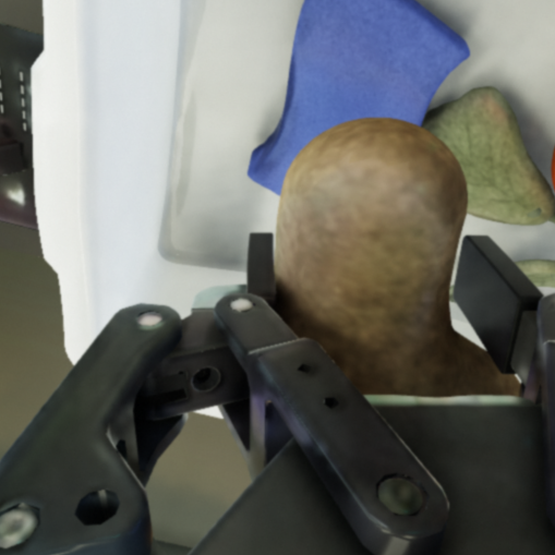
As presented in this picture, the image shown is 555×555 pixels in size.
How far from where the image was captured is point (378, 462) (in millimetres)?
77

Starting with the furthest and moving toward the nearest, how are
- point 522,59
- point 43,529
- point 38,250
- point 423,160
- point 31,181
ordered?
point 38,250 > point 31,181 > point 522,59 > point 423,160 > point 43,529

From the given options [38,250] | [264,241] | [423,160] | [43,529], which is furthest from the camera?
[38,250]

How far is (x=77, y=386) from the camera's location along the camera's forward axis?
0.321ft

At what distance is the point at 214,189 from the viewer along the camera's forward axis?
1.113 feet

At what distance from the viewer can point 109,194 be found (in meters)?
0.250

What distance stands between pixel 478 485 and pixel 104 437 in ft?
0.178

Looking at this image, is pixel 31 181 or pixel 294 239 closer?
pixel 294 239

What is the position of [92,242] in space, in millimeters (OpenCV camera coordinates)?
(-79, -15, 248)

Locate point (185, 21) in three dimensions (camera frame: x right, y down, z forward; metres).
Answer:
(-0.042, -0.119, 0.263)

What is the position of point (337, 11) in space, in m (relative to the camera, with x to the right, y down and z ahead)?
(0.025, -0.113, 0.240)

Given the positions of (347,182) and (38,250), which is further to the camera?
(38,250)

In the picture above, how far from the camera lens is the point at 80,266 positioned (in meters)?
0.254

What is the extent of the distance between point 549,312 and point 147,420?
87mm

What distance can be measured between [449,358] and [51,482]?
0.091 meters

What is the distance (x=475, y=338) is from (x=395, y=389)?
10.75 inches

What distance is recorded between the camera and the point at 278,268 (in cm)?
13.7

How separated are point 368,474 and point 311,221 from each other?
0.194 ft

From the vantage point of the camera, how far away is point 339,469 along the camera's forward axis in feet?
0.251

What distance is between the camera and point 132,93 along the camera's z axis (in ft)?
0.764

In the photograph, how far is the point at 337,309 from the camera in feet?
0.415

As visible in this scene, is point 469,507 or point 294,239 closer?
point 469,507

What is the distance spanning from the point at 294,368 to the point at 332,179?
0.133ft
